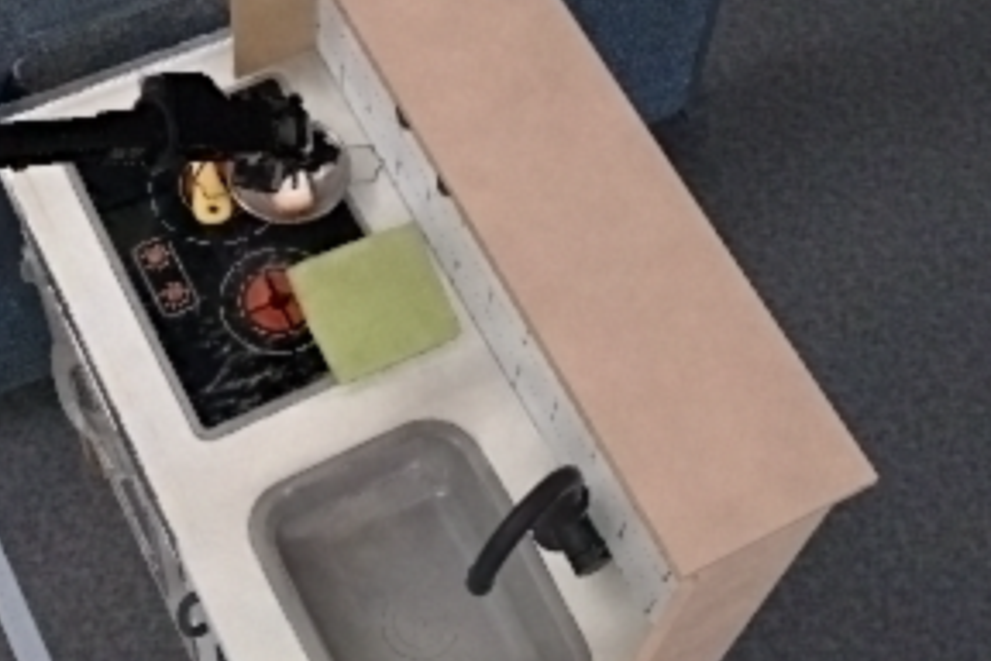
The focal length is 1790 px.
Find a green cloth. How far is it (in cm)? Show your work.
Location: (342, 304)
Edge pixels: (310, 329), (436, 277)
Apparent span = √((436 − 310)² + (329 − 277)²) = 136 px
Actual span ≈ 10.8 cm
Distance from the camera = focal length × actual span ÷ apparent span = 1790 × 10.8 ÷ 136 = 142.1 cm
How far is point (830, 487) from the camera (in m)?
0.87
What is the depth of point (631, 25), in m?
2.09
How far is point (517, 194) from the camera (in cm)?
93.9
